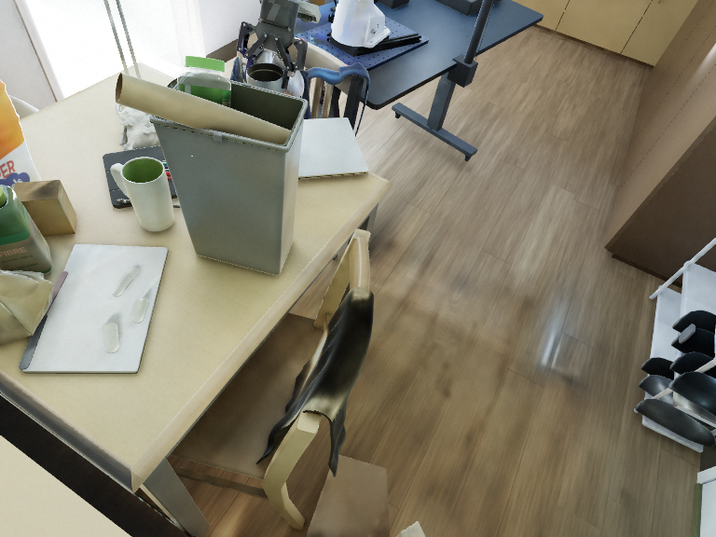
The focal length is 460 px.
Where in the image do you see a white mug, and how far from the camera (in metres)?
(146, 205), 0.961 metres

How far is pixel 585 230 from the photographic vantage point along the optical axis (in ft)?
7.879

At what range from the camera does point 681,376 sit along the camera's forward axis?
1.544 metres

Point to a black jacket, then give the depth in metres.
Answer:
(335, 381), 0.752 metres

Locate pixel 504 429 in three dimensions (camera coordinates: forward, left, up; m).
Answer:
(1.672, -0.534, -0.585)

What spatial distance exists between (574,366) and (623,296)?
1.735 ft

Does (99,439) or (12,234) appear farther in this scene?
(12,234)

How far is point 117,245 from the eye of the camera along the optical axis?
39.24 inches

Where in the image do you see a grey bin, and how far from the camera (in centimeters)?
(214, 183), 80.8 centimeters

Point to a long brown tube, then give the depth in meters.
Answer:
(200, 118), 0.703 meters

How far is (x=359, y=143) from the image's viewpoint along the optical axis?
102.36 inches

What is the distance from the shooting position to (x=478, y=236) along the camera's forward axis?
2.268 meters

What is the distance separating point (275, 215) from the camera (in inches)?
33.32

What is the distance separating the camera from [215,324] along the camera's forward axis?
0.910 m

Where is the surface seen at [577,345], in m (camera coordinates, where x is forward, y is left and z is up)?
(1.945, -0.930, -0.326)

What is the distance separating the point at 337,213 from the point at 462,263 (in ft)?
3.735

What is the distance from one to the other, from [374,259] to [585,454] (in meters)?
1.117

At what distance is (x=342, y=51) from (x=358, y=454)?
1.386 meters

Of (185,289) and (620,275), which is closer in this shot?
(185,289)

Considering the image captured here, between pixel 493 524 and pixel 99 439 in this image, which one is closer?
pixel 99 439

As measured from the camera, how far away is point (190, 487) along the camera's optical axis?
1.418 metres
